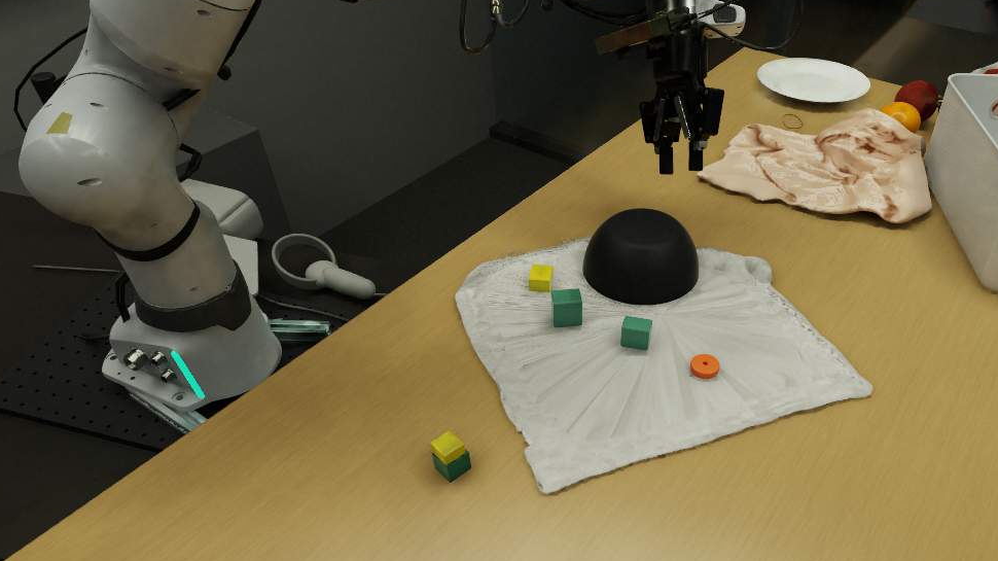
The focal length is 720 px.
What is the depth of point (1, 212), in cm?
123.1
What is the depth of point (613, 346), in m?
0.925
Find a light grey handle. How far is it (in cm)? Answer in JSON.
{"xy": [350, 286], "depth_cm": 111.1}
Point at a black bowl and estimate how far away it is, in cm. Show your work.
Position in the image: (654, 248)
Edges: (586, 249), (698, 263)
Span in pixels = sqrt((698 - 586)^2 + (263 - 249)^2) = 113 px
True span: about 15.7 cm
Depth = focal length * true span / span in pixels = 720 * 15.7 / 113 = 100.0 cm
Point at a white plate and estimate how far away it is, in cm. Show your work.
Position in the image: (841, 80)
Edges: (757, 75), (870, 86)
Span in pixels = sqrt((870 - 757)^2 + (86 - 75)^2) = 114 px
True span: about 22.8 cm
Depth = focal length * true span / span in pixels = 720 * 22.8 / 114 = 144.0 cm
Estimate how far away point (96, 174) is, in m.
0.642
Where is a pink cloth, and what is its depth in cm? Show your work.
Position in the image: (802, 174)
Edges: (729, 143), (925, 172)
Span in pixels = sqrt((925 - 729)^2 + (172 - 143)^2) = 198 px
True span: about 33.2 cm
Depth = focal length * true span / span in pixels = 720 * 33.2 / 198 = 120.7 cm
